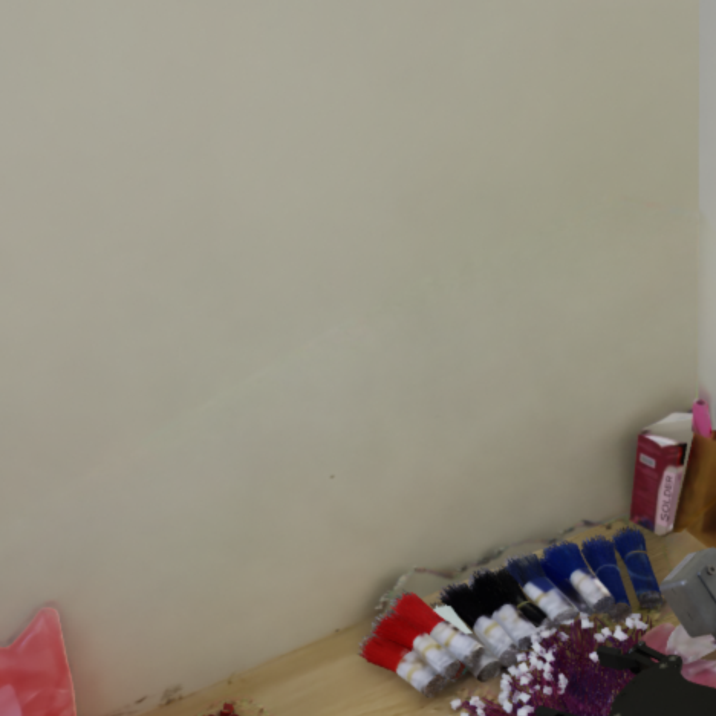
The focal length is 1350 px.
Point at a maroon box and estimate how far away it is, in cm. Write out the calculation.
Position in the image: (652, 504)
Opposite edges: (647, 529), (663, 437)
Size in the image = sqrt((663 - 647)^2 + (529 - 437)^2) = 93 px
Real size ≈ 10.9 cm
Depth = focal length * real size / size in the image = 1350 * 10.9 / 93 = 158.2 cm
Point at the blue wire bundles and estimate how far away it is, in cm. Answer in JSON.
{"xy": [603, 553], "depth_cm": 149.2}
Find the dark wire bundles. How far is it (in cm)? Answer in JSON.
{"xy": [530, 571], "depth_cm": 146.2}
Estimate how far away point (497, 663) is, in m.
1.379
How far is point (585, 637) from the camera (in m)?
1.407
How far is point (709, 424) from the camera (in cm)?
149.7
